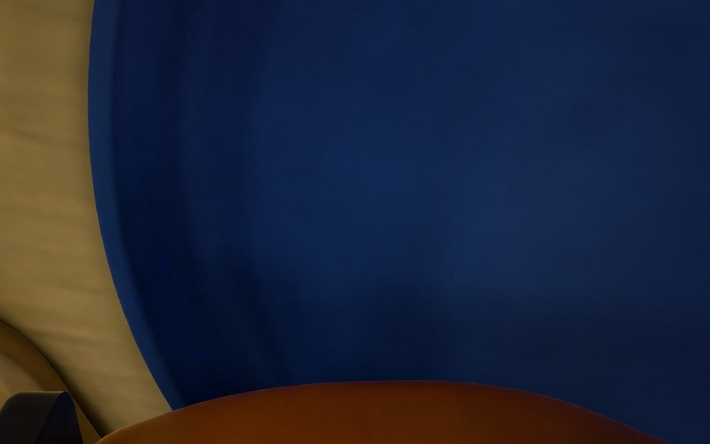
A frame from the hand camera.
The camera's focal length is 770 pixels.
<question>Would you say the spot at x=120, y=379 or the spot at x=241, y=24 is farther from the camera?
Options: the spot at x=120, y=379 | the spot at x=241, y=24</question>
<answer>the spot at x=120, y=379</answer>
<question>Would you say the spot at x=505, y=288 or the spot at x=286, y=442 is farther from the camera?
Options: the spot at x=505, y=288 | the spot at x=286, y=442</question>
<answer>the spot at x=505, y=288</answer>
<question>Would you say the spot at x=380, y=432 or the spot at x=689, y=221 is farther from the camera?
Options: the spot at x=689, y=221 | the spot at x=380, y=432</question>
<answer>the spot at x=689, y=221</answer>
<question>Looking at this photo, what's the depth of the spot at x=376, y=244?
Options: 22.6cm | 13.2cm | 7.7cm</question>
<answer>13.2cm</answer>
